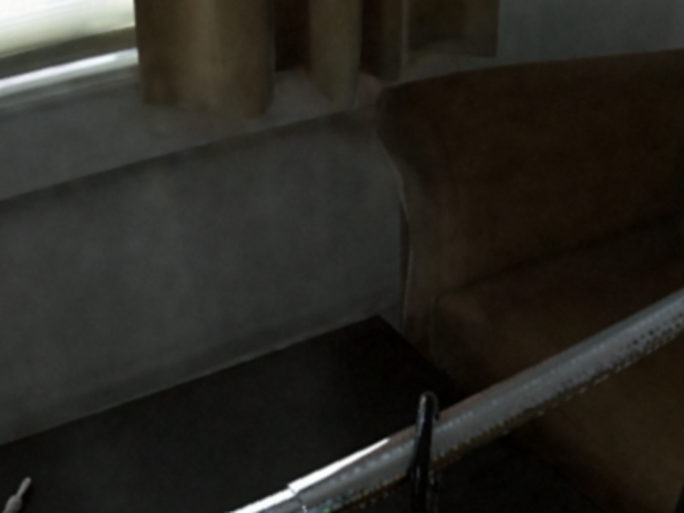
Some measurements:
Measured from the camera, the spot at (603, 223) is one hundred twenty-five centimetres away.
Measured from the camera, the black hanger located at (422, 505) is twenty-eight centimetres away.
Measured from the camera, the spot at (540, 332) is one hundred five centimetres away.
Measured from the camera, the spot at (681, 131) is one hundred twenty-four centimetres away.
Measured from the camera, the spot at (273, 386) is ninety-six centimetres away.
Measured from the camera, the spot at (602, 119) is one hundred fifteen centimetres away.
